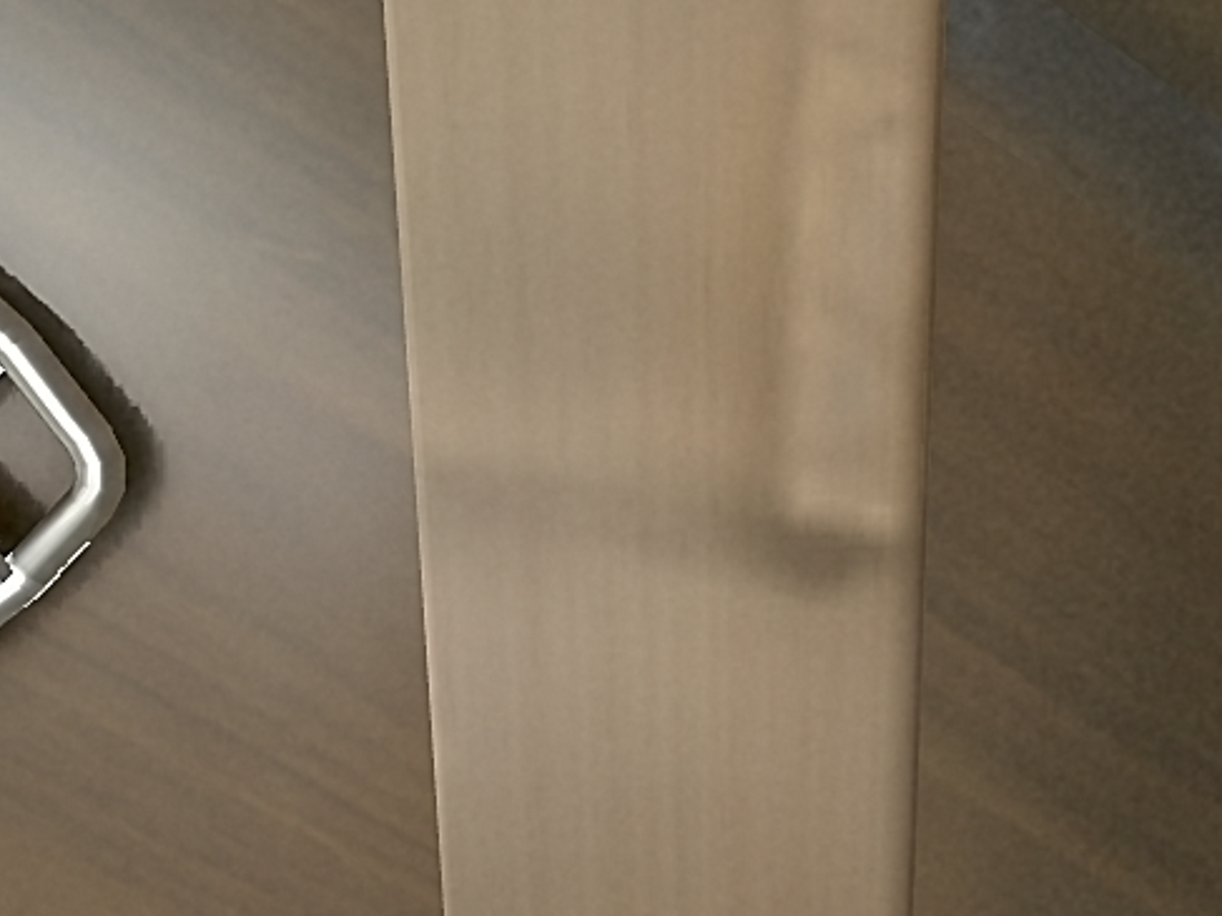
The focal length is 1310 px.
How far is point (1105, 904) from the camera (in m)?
0.20
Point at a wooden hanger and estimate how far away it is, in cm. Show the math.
Pixel: (691, 109)
Edges: (421, 559), (925, 559)
Size in pixels = 925 - 421 = 504 px
Actual size ≈ 2.7 cm
Distance = focal length * actual size / size in pixels = 1310 * 2.7 / 504 = 7.0 cm
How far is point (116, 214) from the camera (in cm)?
17.0
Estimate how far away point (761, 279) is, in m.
0.07
